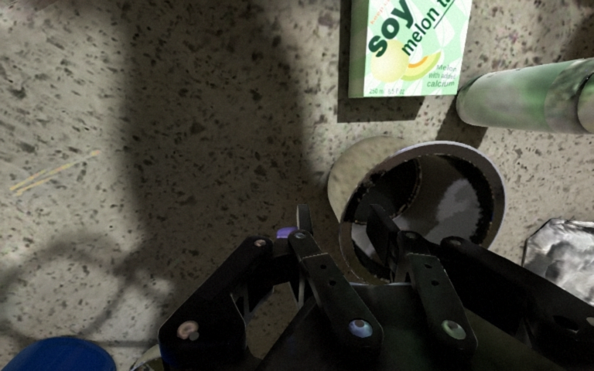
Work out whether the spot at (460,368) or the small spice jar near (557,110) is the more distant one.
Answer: The small spice jar near (557,110) is further away.
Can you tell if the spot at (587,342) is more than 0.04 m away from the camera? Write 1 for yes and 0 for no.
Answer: 1
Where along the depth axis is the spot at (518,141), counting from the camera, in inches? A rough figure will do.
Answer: It's roughly 9 in from the lens.
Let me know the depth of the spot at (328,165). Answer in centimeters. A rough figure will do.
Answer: It's roughly 22 cm from the lens.
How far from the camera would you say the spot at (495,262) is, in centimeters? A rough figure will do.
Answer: It's about 10 cm away.
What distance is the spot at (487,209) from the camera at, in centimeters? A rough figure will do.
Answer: 16 cm, roughly.
